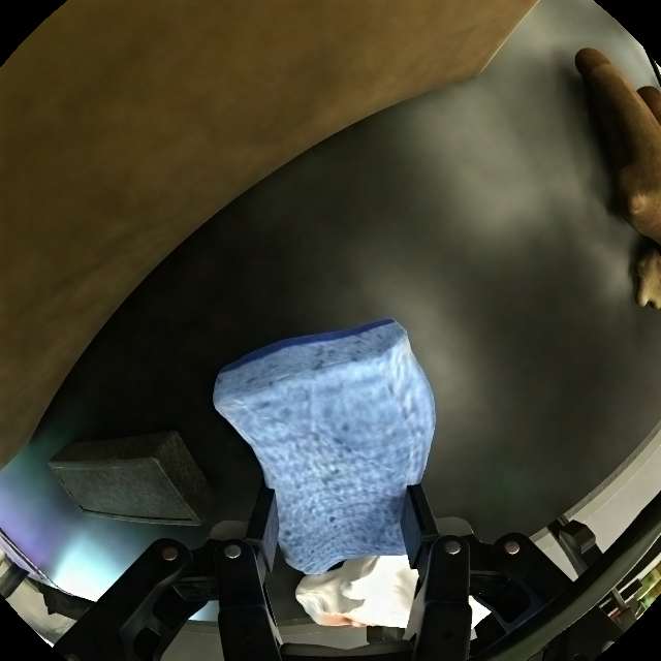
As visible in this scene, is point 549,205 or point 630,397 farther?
point 630,397

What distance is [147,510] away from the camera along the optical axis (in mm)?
130

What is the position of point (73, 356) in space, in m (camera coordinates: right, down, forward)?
(-0.148, 0.015, 0.122)

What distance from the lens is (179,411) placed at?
142mm

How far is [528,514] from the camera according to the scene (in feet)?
0.572

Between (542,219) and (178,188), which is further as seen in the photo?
(542,219)

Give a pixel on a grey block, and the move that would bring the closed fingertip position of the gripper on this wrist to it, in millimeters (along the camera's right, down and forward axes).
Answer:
(150, 479), offset (-101, 16, 11)

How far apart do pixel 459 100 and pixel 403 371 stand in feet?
0.432

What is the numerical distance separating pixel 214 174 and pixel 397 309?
0.304 feet

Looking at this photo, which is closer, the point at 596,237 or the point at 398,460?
the point at 398,460

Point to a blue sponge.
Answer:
(308, 406)

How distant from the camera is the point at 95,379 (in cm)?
13.8

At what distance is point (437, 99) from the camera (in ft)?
0.332

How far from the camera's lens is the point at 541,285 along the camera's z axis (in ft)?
0.409

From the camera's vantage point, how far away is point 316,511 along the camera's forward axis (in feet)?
0.322

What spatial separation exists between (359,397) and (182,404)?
108 mm

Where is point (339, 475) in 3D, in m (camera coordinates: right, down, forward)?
(0.003, 0.051, 0.093)

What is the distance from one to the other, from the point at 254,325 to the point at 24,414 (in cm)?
17.4

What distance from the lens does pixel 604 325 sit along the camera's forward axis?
131 millimetres
